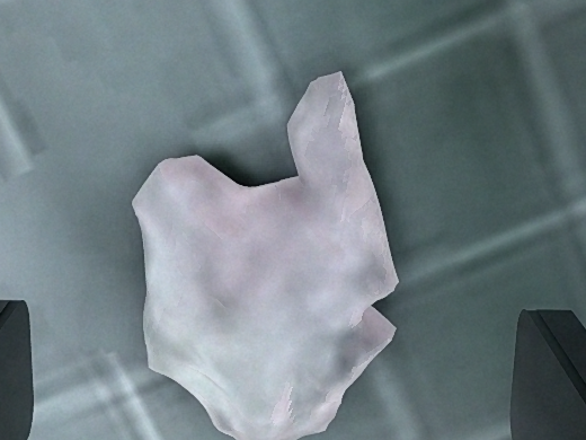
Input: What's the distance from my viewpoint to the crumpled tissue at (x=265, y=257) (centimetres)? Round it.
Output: 17 cm.
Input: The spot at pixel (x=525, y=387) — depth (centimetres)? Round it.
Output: 15 cm.
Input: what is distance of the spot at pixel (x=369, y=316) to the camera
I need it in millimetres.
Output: 183 mm.
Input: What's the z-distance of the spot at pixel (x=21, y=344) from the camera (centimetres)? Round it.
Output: 15 cm.
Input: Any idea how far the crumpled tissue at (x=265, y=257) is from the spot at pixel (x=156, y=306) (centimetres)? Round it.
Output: 2 cm.
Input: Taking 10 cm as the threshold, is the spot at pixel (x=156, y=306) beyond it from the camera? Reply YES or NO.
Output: YES.
